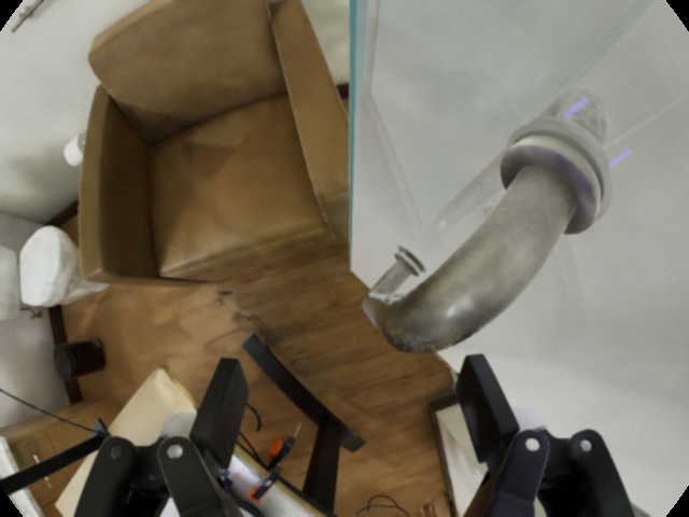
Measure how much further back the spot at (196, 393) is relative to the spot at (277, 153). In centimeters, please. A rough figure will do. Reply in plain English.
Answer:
The gap is 39cm.
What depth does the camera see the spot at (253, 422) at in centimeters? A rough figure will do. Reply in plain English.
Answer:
Roughly 115cm from the viewpoint.
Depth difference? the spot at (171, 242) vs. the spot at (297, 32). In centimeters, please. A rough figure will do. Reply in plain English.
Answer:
About 19cm further away.
